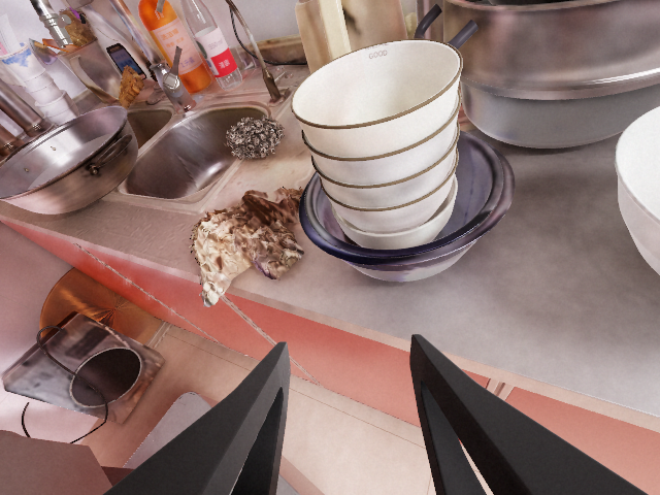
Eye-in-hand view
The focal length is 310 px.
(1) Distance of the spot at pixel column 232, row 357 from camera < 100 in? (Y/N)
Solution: Y
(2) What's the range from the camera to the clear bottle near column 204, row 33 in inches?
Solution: 26.1
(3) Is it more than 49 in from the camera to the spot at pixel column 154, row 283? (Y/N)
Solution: N
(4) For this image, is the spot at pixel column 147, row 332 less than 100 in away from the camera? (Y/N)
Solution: Y
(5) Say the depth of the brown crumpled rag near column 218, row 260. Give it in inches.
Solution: 14.0
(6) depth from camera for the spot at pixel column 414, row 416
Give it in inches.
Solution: 28.3
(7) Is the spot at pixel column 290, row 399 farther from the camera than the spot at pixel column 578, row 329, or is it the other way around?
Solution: spot at pixel column 290, row 399
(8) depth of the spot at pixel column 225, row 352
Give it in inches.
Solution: 48.3
